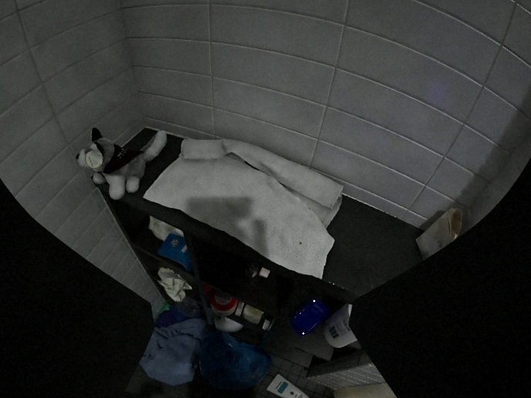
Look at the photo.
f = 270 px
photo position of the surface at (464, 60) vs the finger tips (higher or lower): Higher.
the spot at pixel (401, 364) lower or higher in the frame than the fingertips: Lower.
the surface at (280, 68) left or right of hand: Right.
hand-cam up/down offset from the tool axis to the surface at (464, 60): 8.7 inches up.
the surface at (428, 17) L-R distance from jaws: 10.0 inches right.
